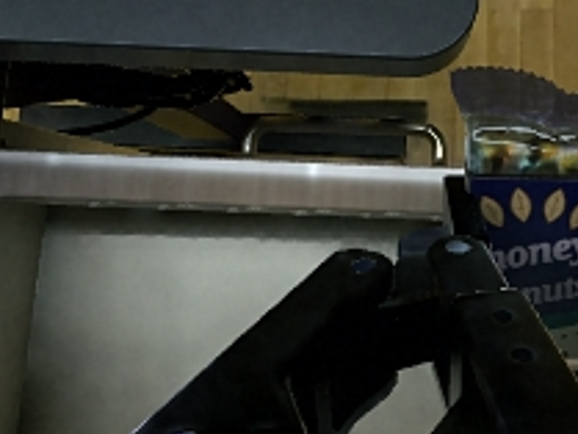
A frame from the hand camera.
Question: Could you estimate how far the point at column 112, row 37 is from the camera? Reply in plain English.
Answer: From where the picture was taken, the point at column 112, row 37 is about 20.8 cm away.

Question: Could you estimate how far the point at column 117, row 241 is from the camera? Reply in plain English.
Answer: From where the picture was taken, the point at column 117, row 241 is about 40.3 cm away.

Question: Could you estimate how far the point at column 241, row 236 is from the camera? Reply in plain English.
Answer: From where the picture was taken, the point at column 241, row 236 is about 38.9 cm away.

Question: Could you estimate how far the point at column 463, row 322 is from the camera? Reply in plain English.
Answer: From where the picture was taken, the point at column 463, row 322 is about 9.7 cm away.

